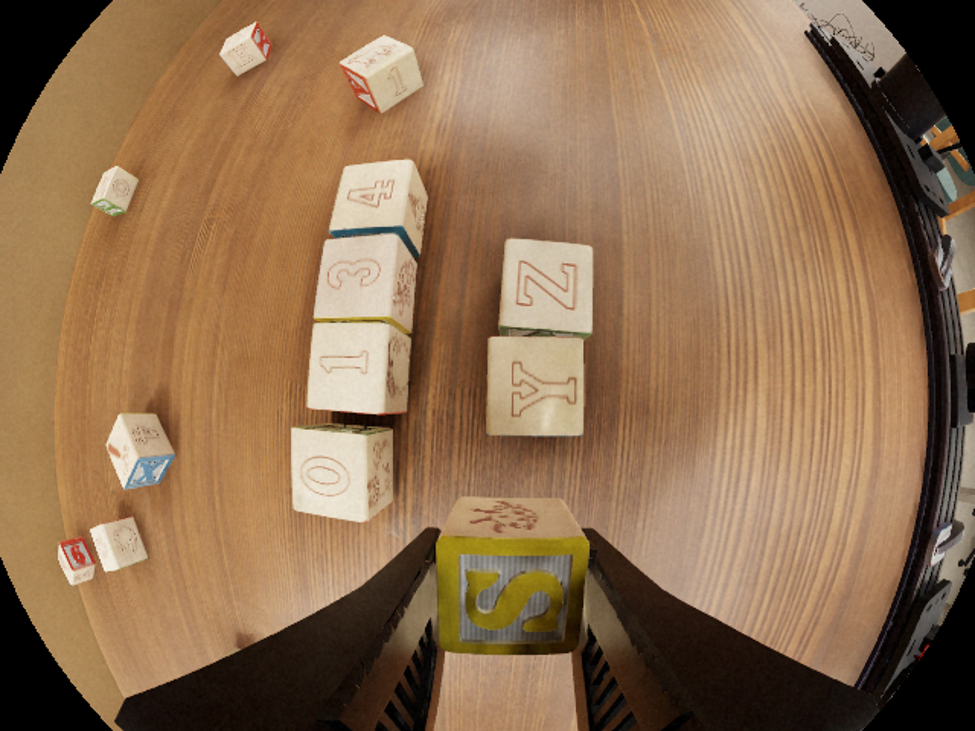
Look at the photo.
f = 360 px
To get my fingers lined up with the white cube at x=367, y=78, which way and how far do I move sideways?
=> 68 millimetres left, roughly.
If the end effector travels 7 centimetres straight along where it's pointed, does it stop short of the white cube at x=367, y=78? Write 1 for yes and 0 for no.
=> 1
